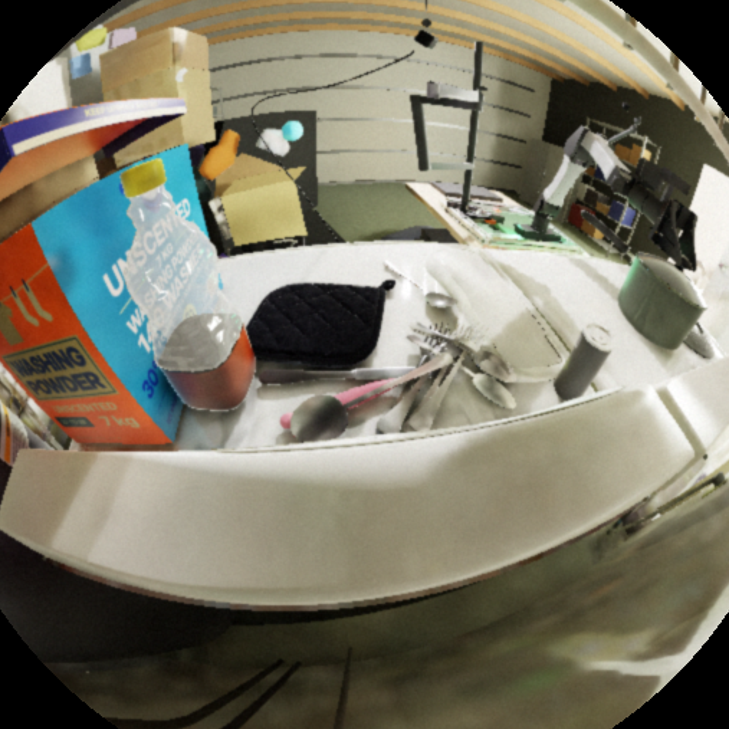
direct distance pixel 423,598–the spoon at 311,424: 96.7 cm
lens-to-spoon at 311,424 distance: 27.3 cm
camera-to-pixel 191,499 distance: 12.4 cm
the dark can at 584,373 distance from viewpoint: 26.6 cm
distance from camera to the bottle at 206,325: 22.8 cm
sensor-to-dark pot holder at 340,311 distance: 38.3 cm
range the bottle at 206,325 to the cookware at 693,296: 72.7 cm
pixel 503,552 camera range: 8.1 cm
